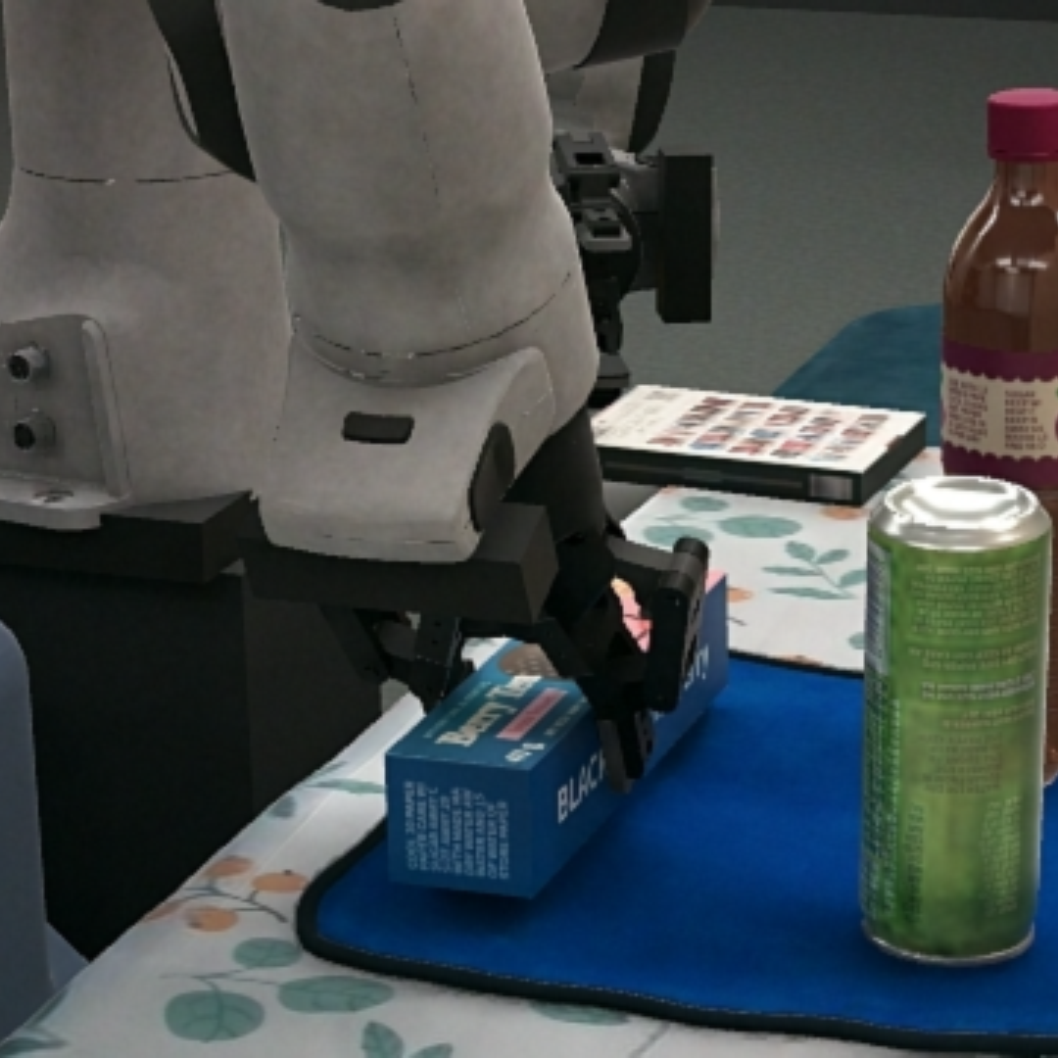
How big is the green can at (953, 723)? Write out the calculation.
True size ≈ 15.3 cm
Edge pixels: (945, 966), (962, 476)
Size in pixels = √((962 − 945)² + (966 − 476)²) = 490 px
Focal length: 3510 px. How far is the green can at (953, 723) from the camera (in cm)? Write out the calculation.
Distance = focal length × true size / size in pixels = 3510 × 15.3 / 490 = 109.6 cm
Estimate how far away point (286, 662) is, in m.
1.532
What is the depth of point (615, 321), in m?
1.757
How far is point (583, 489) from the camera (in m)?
1.097
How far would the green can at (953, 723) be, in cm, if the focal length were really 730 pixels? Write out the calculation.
Distance = focal length × true size / size in pixels = 730 × 15.3 / 490 = 22.8 cm
